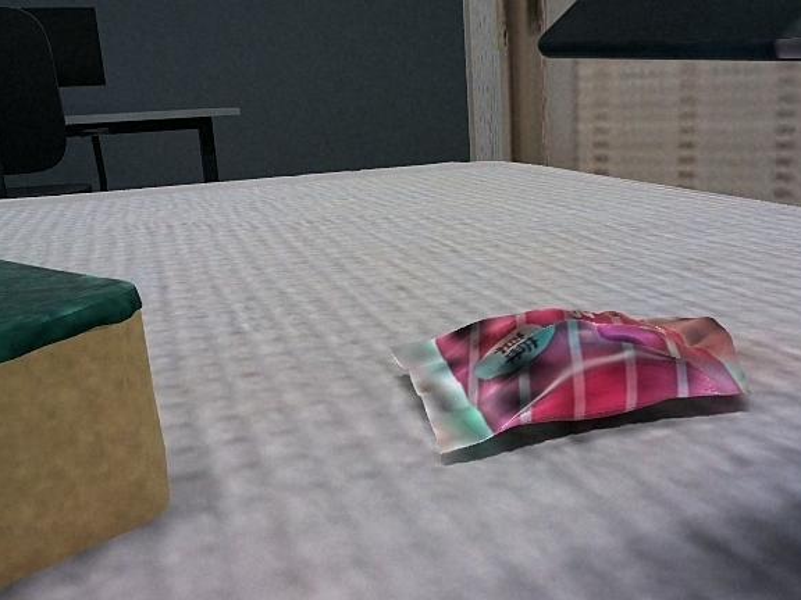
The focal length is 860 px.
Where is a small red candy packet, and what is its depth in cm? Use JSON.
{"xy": [590, 363], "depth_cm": 13.7}
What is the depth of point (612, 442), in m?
0.13
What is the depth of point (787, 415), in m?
0.14
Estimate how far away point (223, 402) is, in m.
0.16
